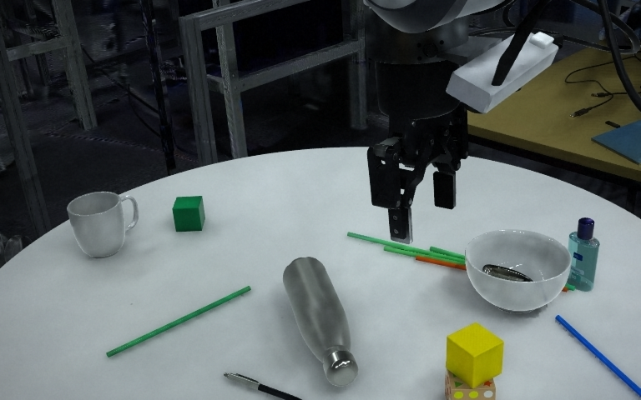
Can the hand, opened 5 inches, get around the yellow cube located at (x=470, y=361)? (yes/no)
Yes

